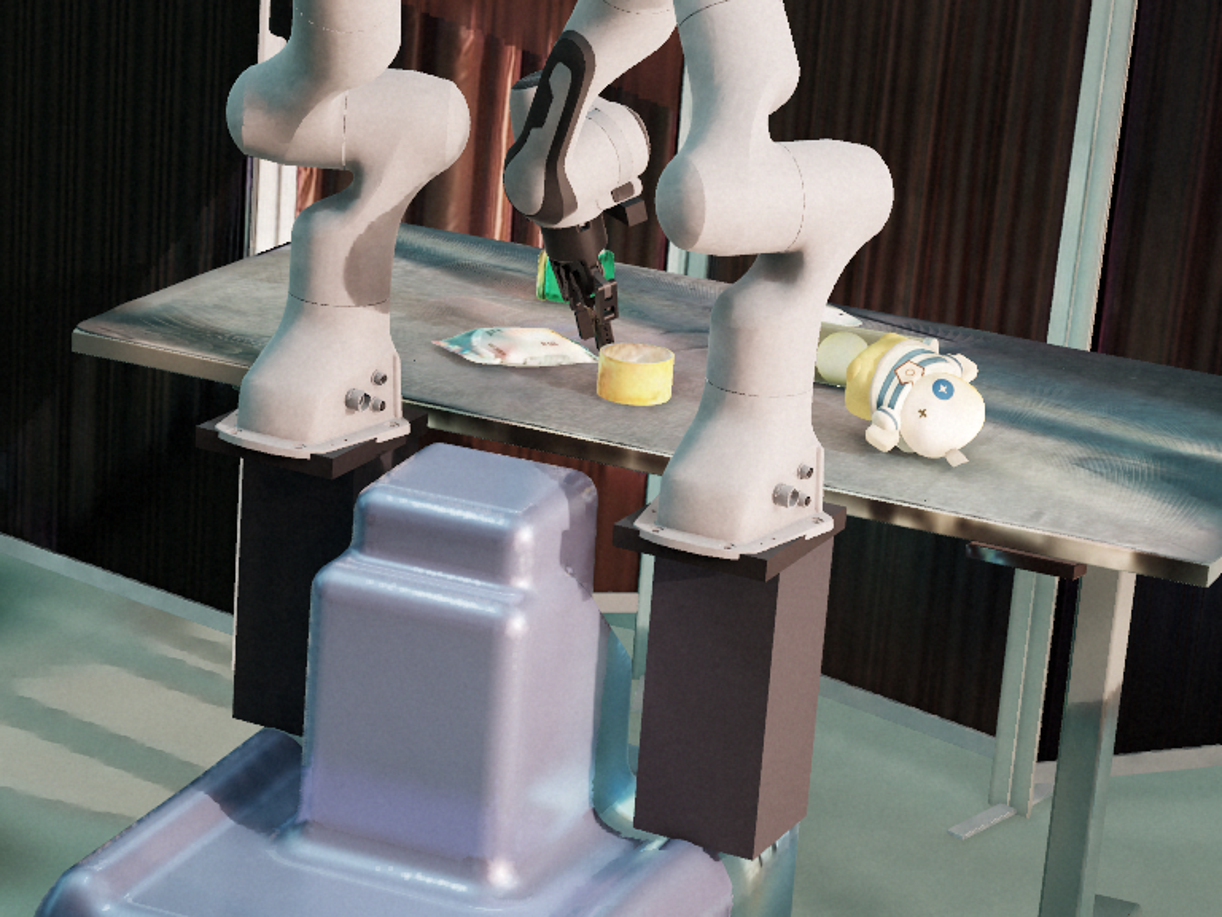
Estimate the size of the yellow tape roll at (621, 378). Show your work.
Real span ≈ 8.6 cm
Edge pixels: (598, 370), (672, 376)
Apparent span = √((672 − 598)² + (376 − 370)²) = 74 px
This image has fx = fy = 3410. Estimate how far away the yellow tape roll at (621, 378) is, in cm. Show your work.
Distance from the camera = focal length × real span ÷ apparent span = 3410 × 8.6 ÷ 74 = 396.3 cm
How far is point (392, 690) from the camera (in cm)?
344.4
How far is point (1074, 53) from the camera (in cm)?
440.1
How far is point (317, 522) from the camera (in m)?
3.69
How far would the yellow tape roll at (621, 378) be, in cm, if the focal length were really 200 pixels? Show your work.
Distance from the camera = focal length × real span ÷ apparent span = 200 × 8.6 ÷ 74 = 23.2 cm
